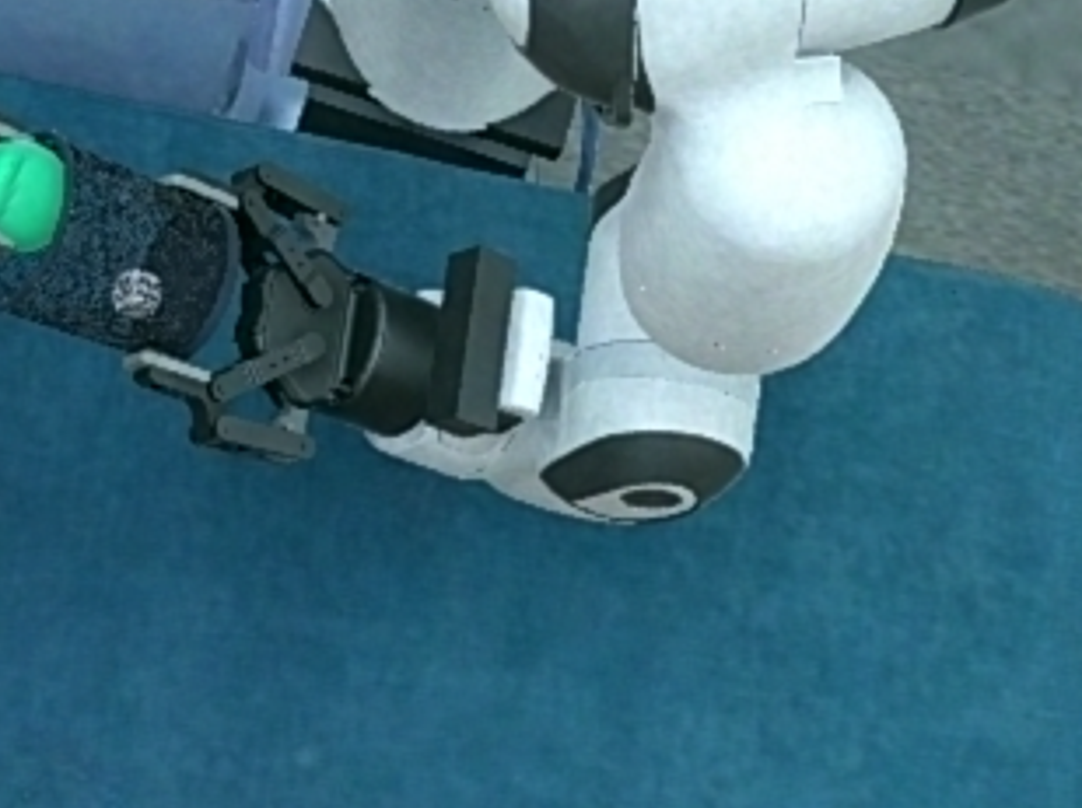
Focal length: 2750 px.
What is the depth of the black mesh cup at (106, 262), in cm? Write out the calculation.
Actual size ~ 8.2 cm
Opposite edges: (74, 335), (146, 176)
Apparent size = sqrt((146 - 74)**2 + (335 - 176)**2) = 175 px
Depth = focal length * actual size / apparent size = 2750 * 8.2 / 175 = 128.9 cm
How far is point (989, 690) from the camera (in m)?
1.636
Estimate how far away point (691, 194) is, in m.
1.072
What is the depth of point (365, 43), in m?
1.625
